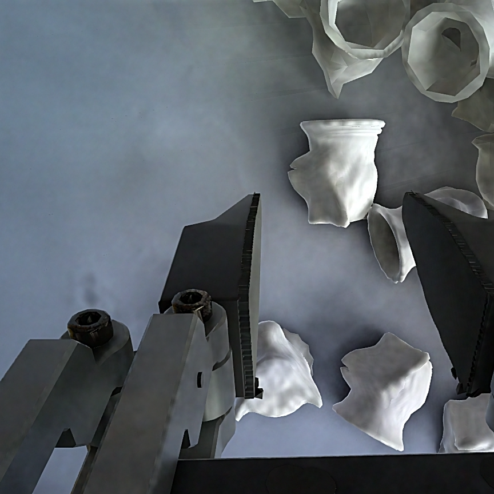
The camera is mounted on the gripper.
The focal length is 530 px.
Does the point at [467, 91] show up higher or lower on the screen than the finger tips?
higher
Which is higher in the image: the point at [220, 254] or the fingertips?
the fingertips
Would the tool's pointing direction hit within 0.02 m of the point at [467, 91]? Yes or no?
no
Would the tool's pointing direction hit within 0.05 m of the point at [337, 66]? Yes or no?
yes
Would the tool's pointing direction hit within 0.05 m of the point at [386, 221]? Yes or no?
yes
